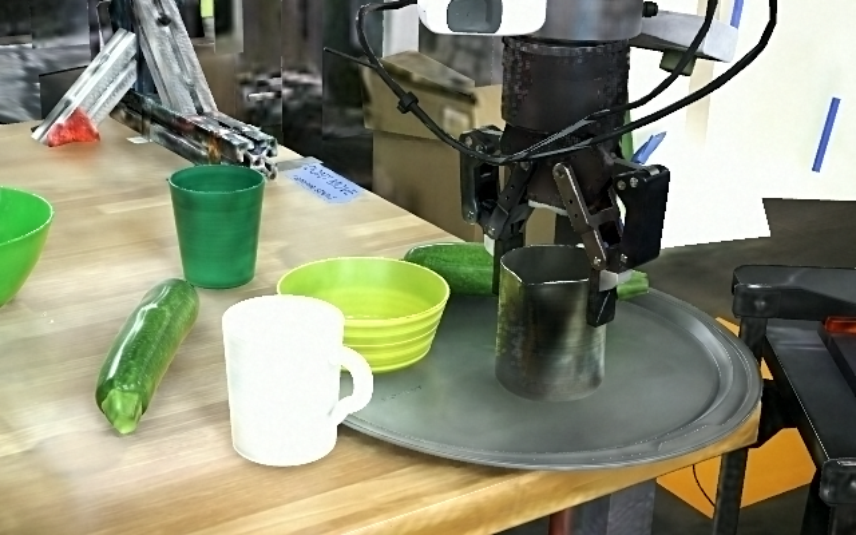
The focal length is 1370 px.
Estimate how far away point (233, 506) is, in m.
0.777
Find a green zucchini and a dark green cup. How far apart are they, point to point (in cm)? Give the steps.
Green zucchini: pixel (139, 383), depth ≈ 85.9 cm
Dark green cup: pixel (209, 228), depth ≈ 105.1 cm
Difference in the image plane ≈ 10.3 cm
Depth difference = 105.1 - 85.9 = 19.2 cm
Total distance = √(difference in the image plane² + depth difference²) = √(10.3² + 19.2²) = 21.8 cm
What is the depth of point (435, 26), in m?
0.772
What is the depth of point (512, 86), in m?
0.801
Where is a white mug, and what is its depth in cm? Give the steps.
Position in the image: (276, 399)
Opposite edges: (292, 295), (307, 462)
Size in pixels = √((307 - 292)² + (462 - 295)²) = 168 px
True size ≈ 10.4 cm
Distance from the camera = focal length × true size / size in pixels = 1370 × 10.4 / 168 = 84.8 cm
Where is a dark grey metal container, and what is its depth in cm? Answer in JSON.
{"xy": [535, 293], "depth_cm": 82.6}
